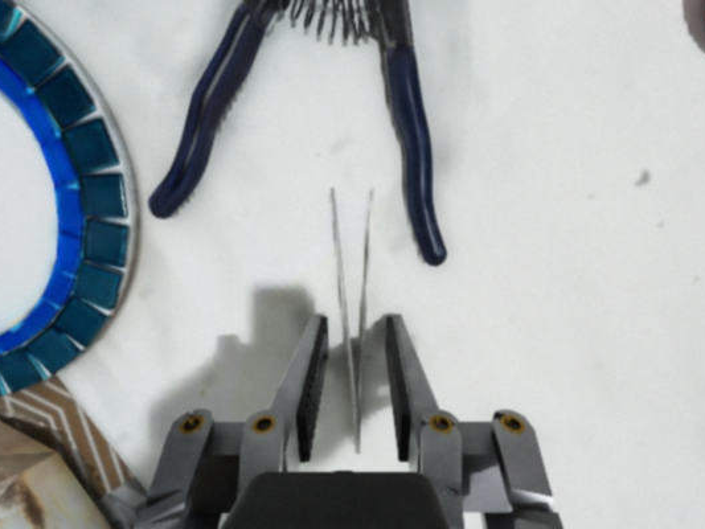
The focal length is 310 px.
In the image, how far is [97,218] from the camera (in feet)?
0.49

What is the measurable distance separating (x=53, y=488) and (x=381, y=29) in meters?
0.27

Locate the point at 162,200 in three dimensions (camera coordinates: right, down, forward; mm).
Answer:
(-85, -29, 142)

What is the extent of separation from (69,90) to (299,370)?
15.6 centimetres

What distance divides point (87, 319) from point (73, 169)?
7.0 cm

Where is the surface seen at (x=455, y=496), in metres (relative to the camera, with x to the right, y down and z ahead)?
(0.022, 0.049, 0.065)

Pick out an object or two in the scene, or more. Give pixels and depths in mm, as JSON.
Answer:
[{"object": "blue handled tile nippers", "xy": [415, 117], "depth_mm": 132}]

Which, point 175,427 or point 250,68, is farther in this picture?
point 250,68

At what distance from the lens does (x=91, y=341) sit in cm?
15.8

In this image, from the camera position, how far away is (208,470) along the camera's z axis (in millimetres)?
83

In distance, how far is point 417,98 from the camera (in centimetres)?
13.1

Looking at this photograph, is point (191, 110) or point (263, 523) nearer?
point (263, 523)

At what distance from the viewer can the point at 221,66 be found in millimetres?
131

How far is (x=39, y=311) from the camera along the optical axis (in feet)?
0.51

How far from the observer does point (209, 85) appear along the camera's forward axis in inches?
5.20

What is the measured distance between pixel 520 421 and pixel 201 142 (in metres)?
0.16

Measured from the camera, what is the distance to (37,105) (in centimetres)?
14.0

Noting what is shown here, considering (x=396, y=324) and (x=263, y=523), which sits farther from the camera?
(x=396, y=324)
